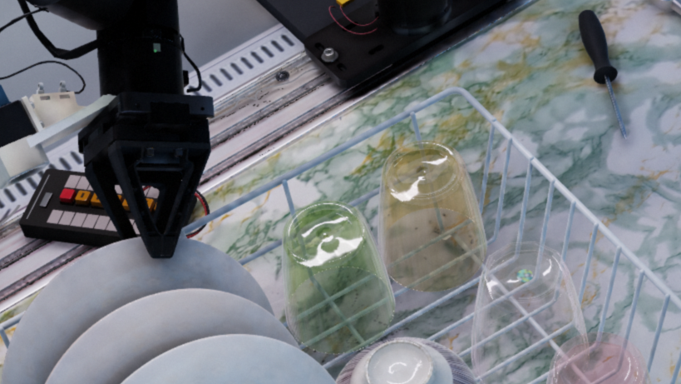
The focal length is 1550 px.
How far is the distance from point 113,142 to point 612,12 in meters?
0.55

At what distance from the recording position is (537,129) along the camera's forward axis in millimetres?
1293

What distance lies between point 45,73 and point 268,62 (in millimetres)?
208

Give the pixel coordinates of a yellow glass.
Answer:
(448,233)

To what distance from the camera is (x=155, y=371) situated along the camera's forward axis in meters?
0.95

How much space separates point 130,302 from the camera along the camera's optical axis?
0.99 m

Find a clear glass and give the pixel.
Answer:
(518,280)

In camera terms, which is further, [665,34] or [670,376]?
[665,34]

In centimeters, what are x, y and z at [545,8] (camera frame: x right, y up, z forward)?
(18.4, 16.4, 139.0)

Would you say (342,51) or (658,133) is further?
(342,51)

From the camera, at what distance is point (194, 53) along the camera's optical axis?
140.9 cm

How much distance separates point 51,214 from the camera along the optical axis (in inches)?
50.20

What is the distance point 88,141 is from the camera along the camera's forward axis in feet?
3.48

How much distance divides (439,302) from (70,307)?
0.28 m

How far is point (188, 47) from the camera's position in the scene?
1416 mm

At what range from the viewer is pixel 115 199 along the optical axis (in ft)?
3.44

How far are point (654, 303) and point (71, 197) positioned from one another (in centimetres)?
47.7

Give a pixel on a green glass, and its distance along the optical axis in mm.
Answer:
[346,284], 1084 mm

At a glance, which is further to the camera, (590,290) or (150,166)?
(590,290)

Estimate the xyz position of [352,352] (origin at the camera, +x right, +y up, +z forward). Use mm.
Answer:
(9, -117, 1132)

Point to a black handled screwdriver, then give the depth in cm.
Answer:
(604, 68), 130.3 cm
